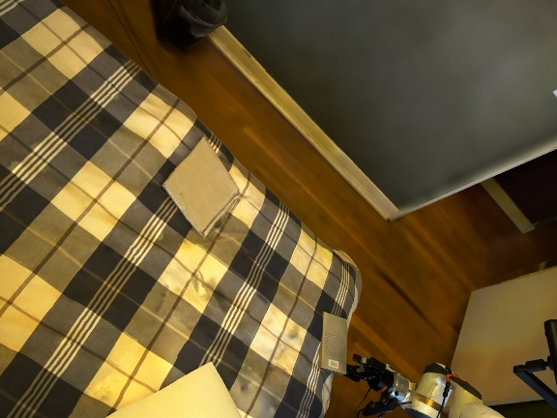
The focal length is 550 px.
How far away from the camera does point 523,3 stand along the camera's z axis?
211.9 centimetres

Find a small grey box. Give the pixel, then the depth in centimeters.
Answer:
(333, 342), 168.2 centimeters

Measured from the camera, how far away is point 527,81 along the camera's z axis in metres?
2.33

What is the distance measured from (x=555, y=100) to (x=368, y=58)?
839 mm

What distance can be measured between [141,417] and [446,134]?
1998 mm

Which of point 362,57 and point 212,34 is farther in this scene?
point 212,34

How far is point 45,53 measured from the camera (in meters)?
1.41

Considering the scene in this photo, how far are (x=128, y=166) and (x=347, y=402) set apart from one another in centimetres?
160.6

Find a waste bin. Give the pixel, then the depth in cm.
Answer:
[188, 27], 247.7 cm

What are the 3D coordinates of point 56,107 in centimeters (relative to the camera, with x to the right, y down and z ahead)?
(-53.0, -24.2, 136.5)

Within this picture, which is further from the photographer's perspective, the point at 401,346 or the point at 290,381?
the point at 401,346

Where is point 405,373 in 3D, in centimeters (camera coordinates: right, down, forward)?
(65.3, 84.7, 281.2)

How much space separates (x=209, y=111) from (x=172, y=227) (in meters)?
1.22

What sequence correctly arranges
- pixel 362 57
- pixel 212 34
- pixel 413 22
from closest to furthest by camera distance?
1. pixel 413 22
2. pixel 362 57
3. pixel 212 34

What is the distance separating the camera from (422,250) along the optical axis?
3.29 m

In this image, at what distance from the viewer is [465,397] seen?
146.6cm

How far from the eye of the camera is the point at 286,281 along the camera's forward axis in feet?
5.44

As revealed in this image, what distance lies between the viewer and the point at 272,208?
5.635 ft

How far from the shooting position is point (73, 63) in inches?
57.28
